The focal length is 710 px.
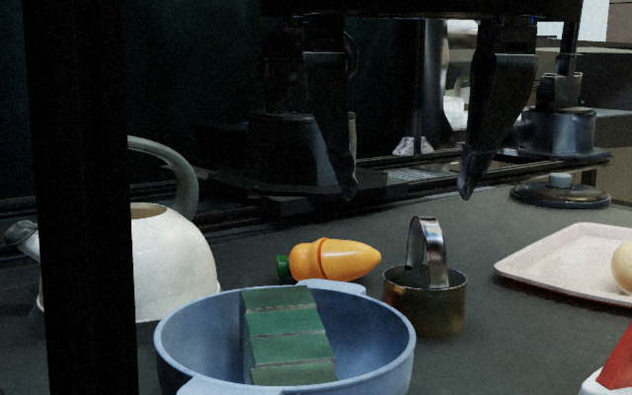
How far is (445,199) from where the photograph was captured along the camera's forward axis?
0.882m

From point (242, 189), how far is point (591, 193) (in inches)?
16.62

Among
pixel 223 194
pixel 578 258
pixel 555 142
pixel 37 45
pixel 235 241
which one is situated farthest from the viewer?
pixel 555 142

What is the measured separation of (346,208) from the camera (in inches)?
32.45

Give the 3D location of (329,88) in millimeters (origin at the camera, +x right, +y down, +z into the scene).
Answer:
(6, -51, 330)

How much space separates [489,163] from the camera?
0.354m

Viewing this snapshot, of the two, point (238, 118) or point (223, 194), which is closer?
point (223, 194)

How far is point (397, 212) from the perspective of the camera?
2.657 ft

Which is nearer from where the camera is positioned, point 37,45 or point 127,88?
point 37,45

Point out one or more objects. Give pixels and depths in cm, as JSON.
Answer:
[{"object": "round container", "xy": [412, 289], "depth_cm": 45.1}, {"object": "green segmented block", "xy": [286, 321], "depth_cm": 34.0}, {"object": "orange toy vegetable", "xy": [309, 256], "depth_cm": 54.5}, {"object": "large black pot lid", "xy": [591, 196], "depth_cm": 84.3}]

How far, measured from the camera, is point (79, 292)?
0.620 ft

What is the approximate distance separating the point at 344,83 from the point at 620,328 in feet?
0.922

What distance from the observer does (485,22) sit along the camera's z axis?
354 millimetres

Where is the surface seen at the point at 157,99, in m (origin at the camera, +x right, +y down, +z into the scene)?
(-0.205, -0.127, 0.917)

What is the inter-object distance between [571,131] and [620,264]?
622mm

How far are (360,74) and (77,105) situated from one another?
0.927 metres

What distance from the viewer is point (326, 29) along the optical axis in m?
0.328

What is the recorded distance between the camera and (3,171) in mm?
796
